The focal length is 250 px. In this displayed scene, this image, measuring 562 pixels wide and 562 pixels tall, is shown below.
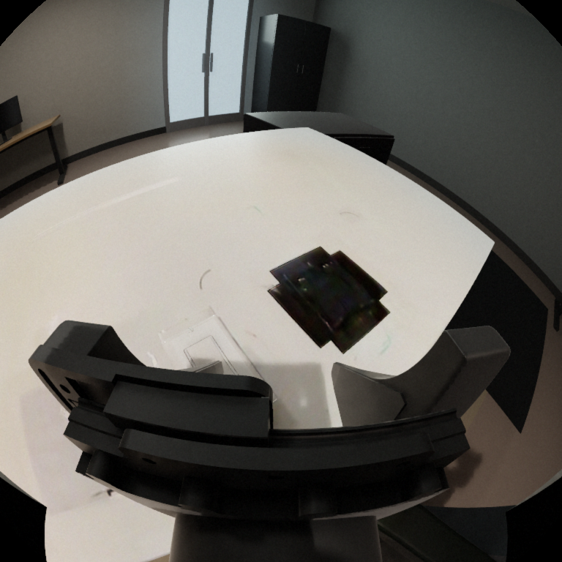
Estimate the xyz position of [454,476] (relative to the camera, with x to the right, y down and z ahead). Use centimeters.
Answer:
(78.4, 88.0, 70.0)

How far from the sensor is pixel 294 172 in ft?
1.864

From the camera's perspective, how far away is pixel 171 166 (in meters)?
0.544

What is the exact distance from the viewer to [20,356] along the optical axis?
0.648ft

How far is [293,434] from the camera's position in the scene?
0.038 m

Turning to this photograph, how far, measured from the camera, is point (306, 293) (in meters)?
0.328

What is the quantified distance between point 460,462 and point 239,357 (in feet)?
4.163

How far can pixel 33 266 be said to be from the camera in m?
0.295

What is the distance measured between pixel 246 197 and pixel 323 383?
0.363 metres

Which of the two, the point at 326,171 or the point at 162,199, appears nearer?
the point at 162,199

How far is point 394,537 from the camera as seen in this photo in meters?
0.247

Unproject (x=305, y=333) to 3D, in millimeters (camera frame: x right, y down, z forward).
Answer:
(29, 61, 289)

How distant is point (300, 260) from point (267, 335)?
0.438 feet

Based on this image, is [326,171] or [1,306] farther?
[326,171]

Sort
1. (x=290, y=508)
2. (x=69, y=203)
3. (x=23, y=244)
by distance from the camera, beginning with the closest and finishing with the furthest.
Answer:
(x=290, y=508), (x=23, y=244), (x=69, y=203)

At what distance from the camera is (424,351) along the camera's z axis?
286 millimetres

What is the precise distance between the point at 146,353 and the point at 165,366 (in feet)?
0.093
